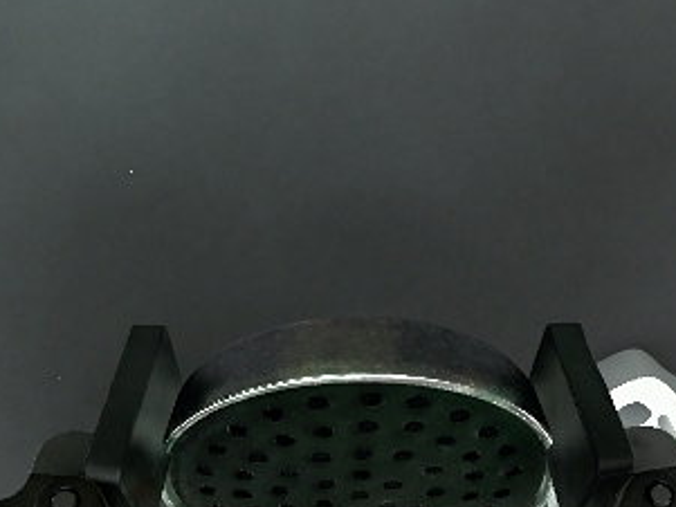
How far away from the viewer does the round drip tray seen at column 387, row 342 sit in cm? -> The round drip tray seen at column 387, row 342 sits about 10.0 centimeters away.
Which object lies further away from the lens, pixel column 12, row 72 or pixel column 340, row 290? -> Pixel column 340, row 290 is the farther one.
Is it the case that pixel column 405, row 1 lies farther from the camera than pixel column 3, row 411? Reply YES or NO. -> NO
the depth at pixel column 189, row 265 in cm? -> 23.7 centimeters.
